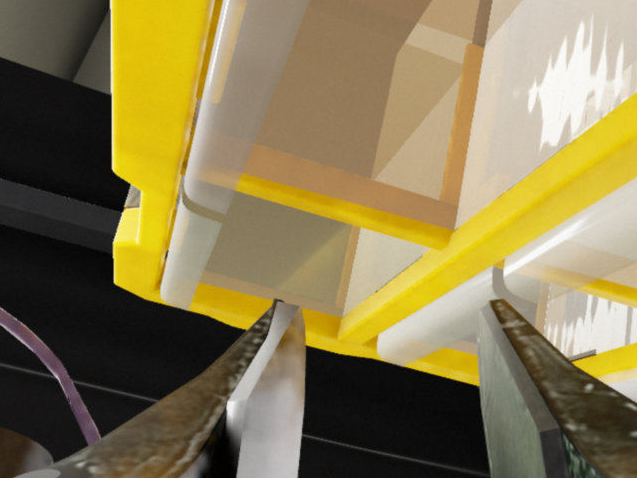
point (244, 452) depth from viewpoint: 0.09 m
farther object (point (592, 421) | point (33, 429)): point (33, 429)
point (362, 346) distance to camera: 0.34 m
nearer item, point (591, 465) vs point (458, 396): point (591, 465)
